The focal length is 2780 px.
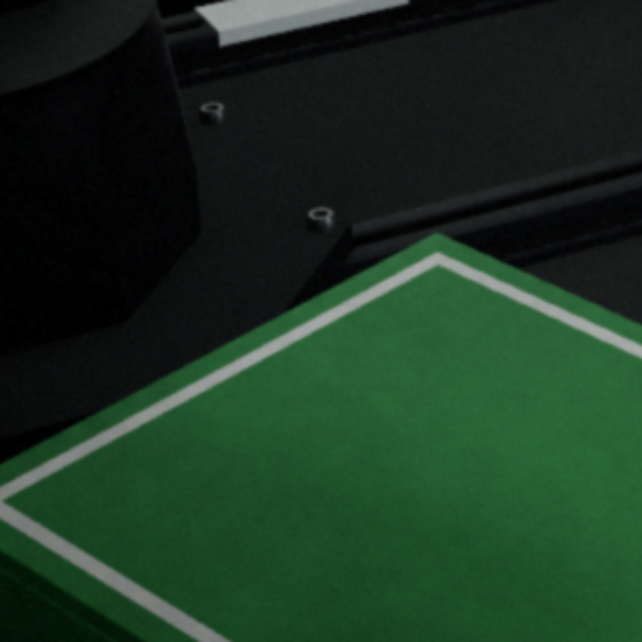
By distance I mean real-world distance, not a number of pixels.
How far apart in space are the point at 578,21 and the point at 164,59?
0.242 metres

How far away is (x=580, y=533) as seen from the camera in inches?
21.41

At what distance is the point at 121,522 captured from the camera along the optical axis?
1.815 feet

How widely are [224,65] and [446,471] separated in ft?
1.256

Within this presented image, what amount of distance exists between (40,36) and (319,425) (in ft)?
0.629

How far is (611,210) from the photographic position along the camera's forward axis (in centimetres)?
81.6

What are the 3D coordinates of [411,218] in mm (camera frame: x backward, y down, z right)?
(-805, -30, 26)

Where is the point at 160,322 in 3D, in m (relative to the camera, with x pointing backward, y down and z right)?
(-0.743, 0.000, -0.043)

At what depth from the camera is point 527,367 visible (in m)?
0.597

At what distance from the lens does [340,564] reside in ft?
1.766

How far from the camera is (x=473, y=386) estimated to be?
59.1 cm

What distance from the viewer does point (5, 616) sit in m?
0.556

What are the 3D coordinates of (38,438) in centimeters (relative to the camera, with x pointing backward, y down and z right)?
(-70.1, 3.0, -7.1)

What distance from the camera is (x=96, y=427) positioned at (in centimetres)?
58.3

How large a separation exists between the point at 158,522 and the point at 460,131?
1.172 ft

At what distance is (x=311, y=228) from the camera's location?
0.781m
